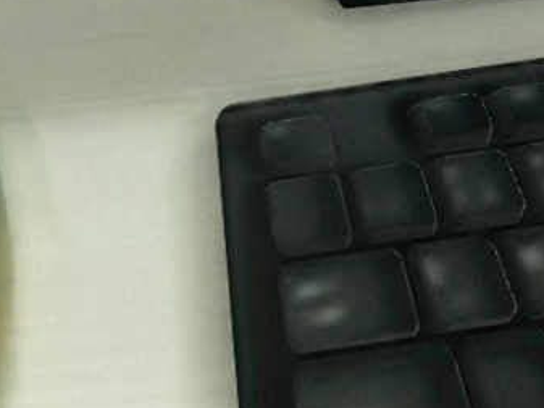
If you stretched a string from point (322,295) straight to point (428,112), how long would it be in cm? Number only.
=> 5.0
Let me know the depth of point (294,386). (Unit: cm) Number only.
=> 6.8
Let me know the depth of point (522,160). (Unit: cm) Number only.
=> 7.4
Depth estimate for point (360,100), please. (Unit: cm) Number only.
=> 8.5
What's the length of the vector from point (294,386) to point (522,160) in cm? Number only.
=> 7.0
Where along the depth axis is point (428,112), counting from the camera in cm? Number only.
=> 7.7
